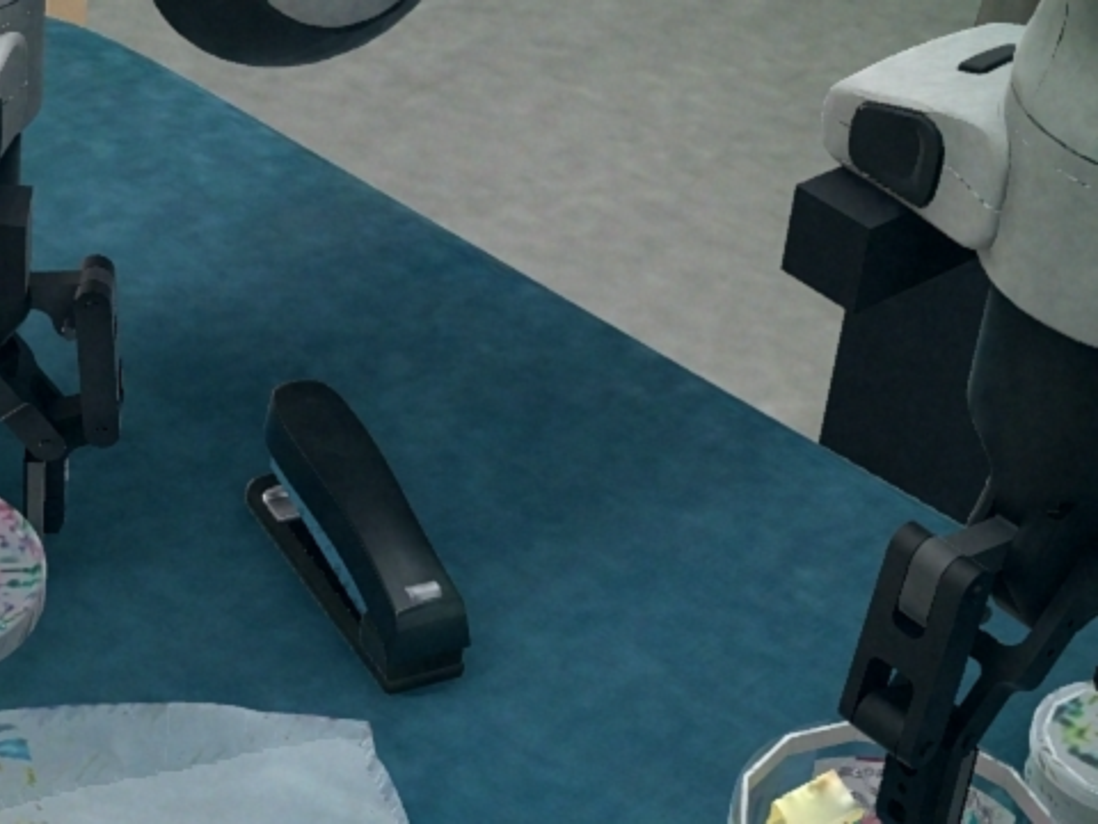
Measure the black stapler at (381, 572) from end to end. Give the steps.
True size ≈ 11.5 cm
Opposite edges: (267, 412), (457, 678)
Apparent size = √((457 - 267)² + (678 - 412)²) = 327 px
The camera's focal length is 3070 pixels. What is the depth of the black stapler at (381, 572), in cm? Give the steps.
Distance = focal length × true size / apparent size = 3070 × 11.5 / 327 = 108.0 cm
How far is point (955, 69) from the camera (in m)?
0.759
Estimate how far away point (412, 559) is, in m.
1.006
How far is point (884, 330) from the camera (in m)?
1.311
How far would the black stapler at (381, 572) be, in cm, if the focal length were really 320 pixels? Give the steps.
Distance = focal length × true size / apparent size = 320 × 11.5 / 327 = 11.3 cm
